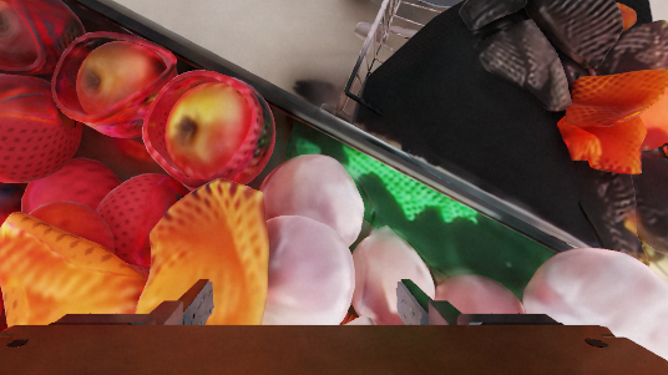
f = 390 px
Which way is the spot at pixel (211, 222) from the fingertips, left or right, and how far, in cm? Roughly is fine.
Just about 5 cm to the left.
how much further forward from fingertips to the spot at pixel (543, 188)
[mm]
305 mm or so.
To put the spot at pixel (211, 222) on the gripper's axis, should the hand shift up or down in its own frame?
It's up in the gripper's frame.
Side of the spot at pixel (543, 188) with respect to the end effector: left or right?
Hmm, right.
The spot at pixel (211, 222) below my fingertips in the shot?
No.
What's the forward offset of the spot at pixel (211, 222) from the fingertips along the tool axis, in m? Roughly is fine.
About 0.04 m, forward only.
